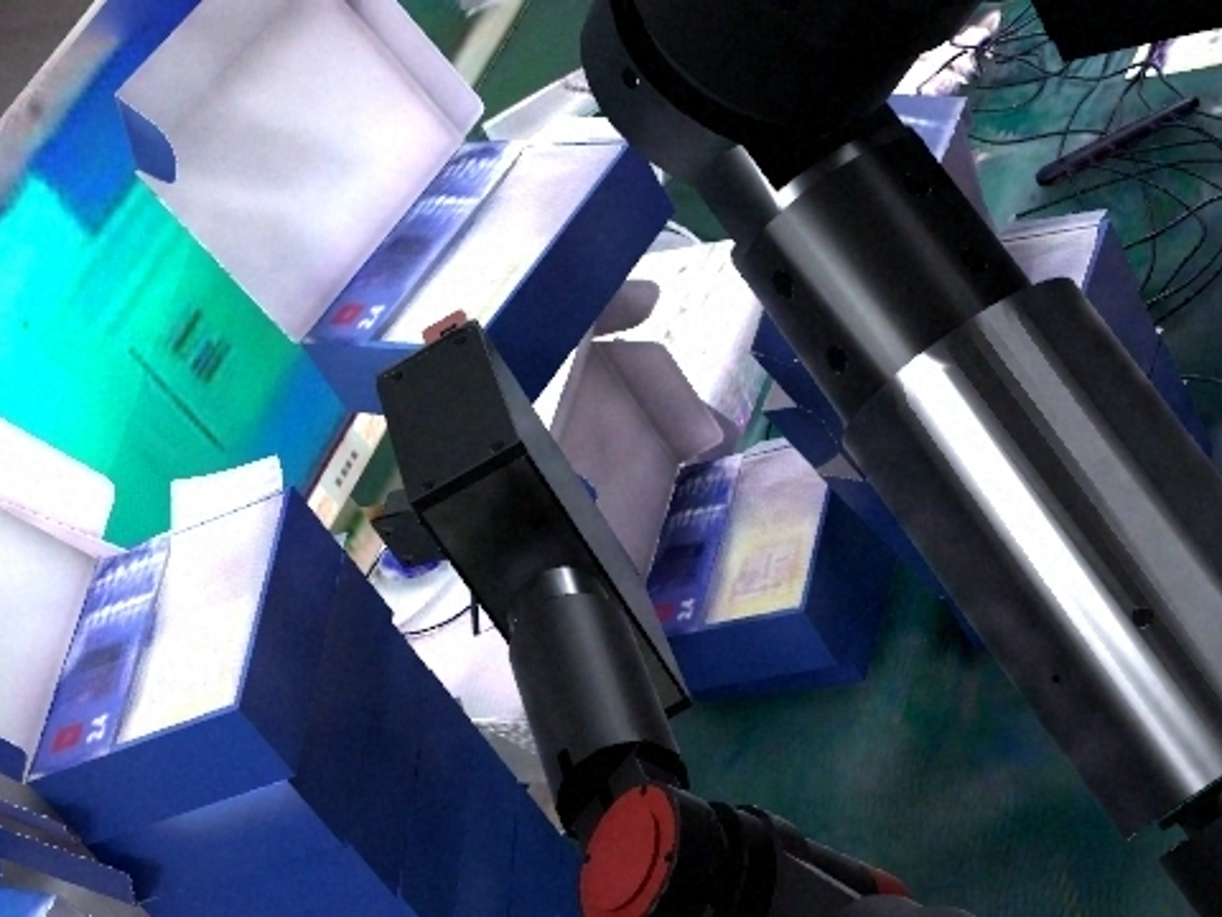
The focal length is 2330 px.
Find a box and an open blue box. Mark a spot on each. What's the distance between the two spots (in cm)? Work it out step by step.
Box: pixel (339, 696), depth ≈ 97.8 cm
Open blue box: pixel (240, 138), depth ≈ 99.3 cm
Gap across the image ≈ 24.0 cm
Depth gap = 99.3 - 97.8 = 1.5 cm
Total distance = sqrt(gap across the image^2 + depth gap^2) = sqrt(24.0^2 + 1.5^2) = 24.0 cm
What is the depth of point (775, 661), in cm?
120.1
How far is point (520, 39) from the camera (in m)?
2.04
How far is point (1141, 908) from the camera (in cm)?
103.9
